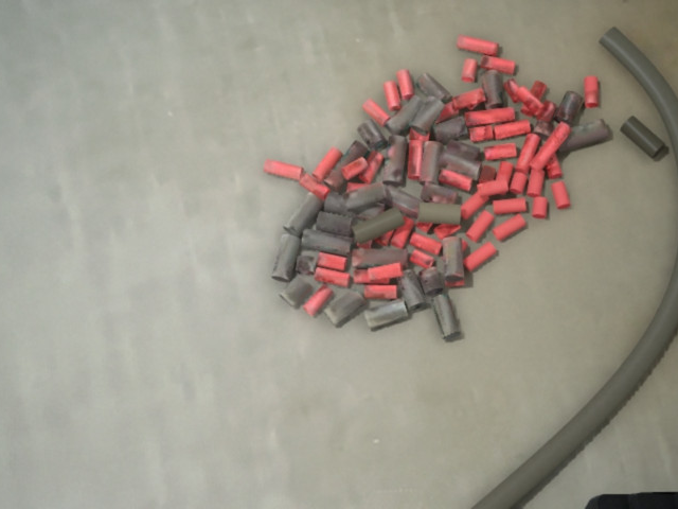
> Distance of the red tube segment near (531, 141) from the lens? In meters, please. A rough figure will do.
Depth: 0.98 m.
> How far are the red tube segment near (531, 141) and the long grey tube near (654, 81) from each other? In meters, please. A rough figure will do.
About 0.08 m, straight-line.
> Quick sanity check: point (444, 274) more than 0.63 m out from the camera?
Yes
> What's the distance from my viewpoint to the long grey tube near (654, 81)? In meters, please. A rough figure will do.
The depth is 0.98 m.
> distance camera the dark grey tube segment near (340, 222)
In meters, please. A rough figure will do.
It's roughly 0.97 m from the lens.
> What's the camera depth reading for point (439, 94)? In meters, please. A rough figure will do.
Maybe 0.99 m.
> Camera distance of point (514, 67)? In meters, please. A rough figure will do.
Point (514, 67) sits about 1.00 m away.
